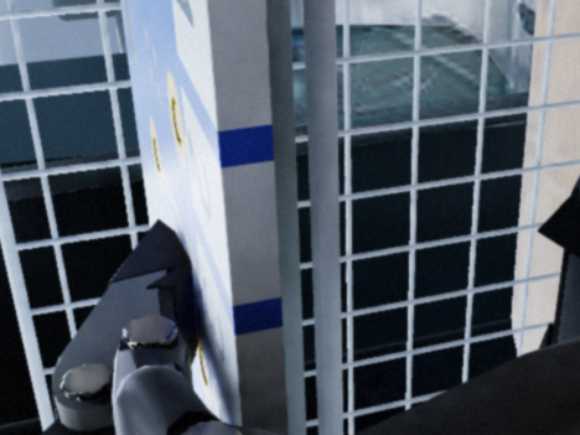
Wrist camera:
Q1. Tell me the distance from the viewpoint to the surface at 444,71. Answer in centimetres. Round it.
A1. 189 centimetres

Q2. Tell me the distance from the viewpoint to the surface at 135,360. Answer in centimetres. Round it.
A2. 13 centimetres

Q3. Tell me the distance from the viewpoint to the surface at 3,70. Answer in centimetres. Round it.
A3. 179 centimetres

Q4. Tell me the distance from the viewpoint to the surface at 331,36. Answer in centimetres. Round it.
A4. 13 centimetres

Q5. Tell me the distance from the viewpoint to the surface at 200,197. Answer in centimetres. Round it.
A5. 14 centimetres

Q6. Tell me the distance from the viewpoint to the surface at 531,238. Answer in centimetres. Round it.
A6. 36 centimetres

